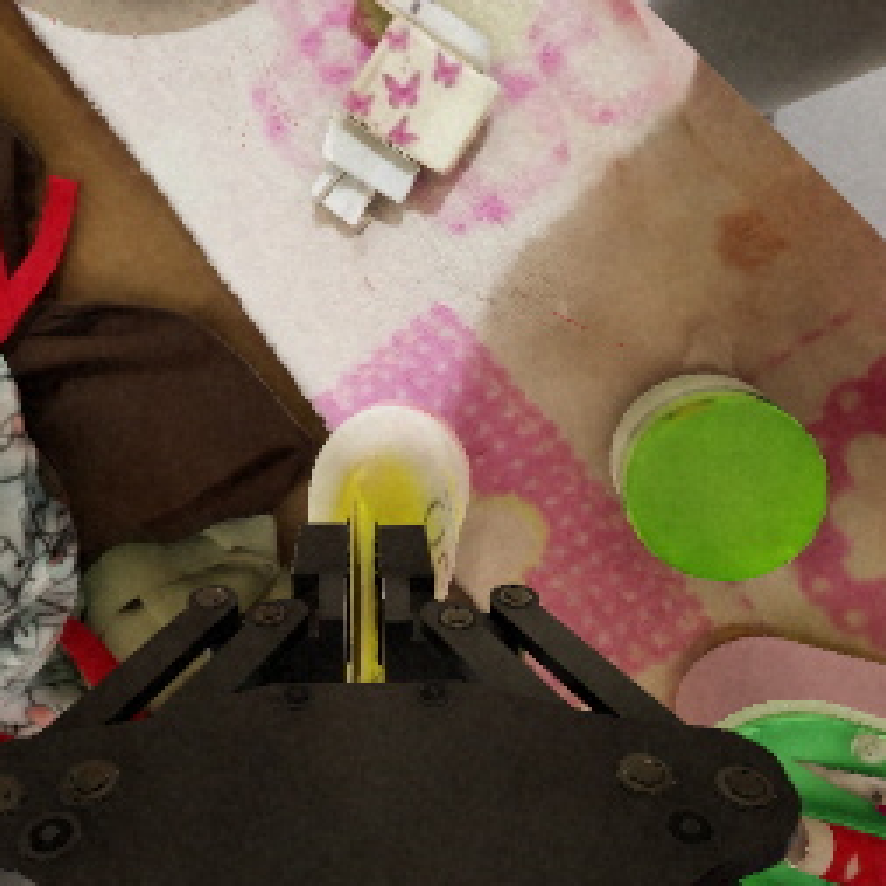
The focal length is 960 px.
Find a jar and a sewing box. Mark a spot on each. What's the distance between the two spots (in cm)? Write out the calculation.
Jar: pixel (758, 471), depth ≈ 32.0 cm
Sewing box: pixel (877, 702), depth ≈ 32.8 cm
Gap across the image ≈ 9.1 cm
Depth gap = 32.8 - 32.0 = 0.8 cm
Straight-line distance = √(gap across the image² + depth gap²) = √(9.1² + 0.8²) = 9.1 cm
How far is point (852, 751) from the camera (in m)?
0.31
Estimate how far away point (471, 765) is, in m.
0.10
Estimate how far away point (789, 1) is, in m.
0.39
